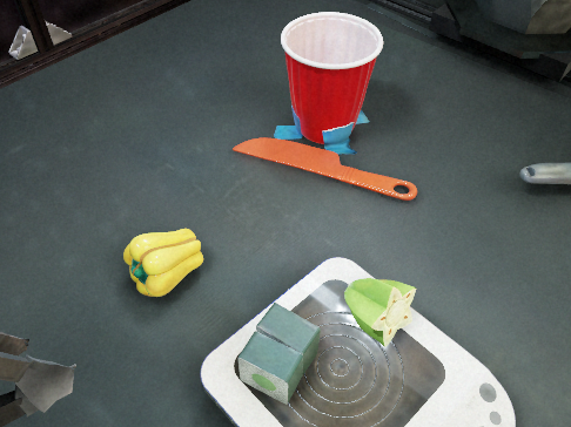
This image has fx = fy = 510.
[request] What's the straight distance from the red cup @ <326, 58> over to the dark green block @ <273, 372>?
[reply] approx. 37.0 cm
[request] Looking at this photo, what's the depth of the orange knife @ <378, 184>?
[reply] approx. 51.8 cm
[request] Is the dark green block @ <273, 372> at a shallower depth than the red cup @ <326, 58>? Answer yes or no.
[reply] yes
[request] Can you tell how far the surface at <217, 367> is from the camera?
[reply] approx. 35.9 cm
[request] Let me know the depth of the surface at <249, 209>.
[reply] approx. 50.3 cm
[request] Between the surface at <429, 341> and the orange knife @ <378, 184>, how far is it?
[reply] approx. 19.0 cm
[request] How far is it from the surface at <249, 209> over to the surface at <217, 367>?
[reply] approx. 18.3 cm
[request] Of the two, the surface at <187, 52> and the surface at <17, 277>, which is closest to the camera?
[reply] the surface at <17, 277>
